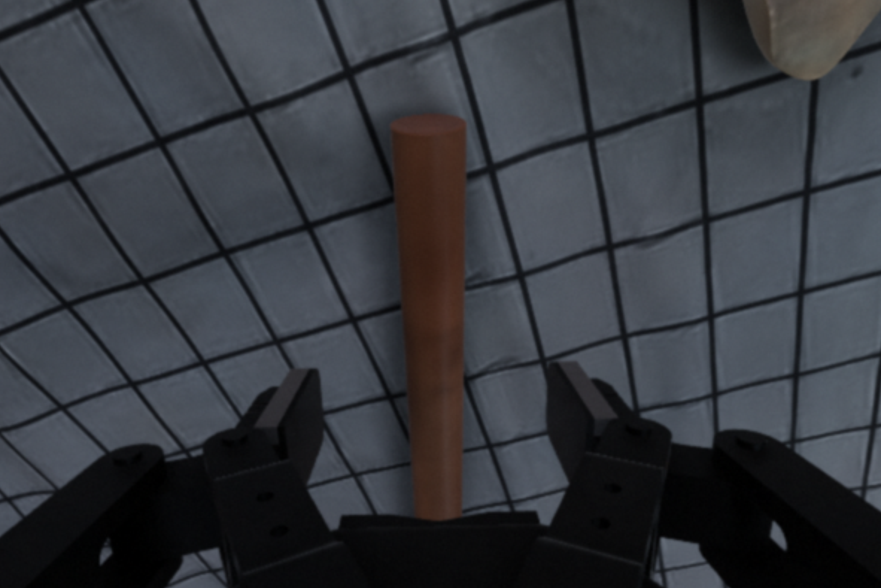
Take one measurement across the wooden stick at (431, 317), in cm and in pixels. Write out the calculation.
Real size ≈ 2.5 cm
Edge pixels: (402, 317), (464, 317)
Size in pixels = 464 − 402 = 62 px
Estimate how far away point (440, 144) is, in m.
0.183
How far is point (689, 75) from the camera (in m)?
0.197
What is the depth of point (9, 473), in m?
0.304
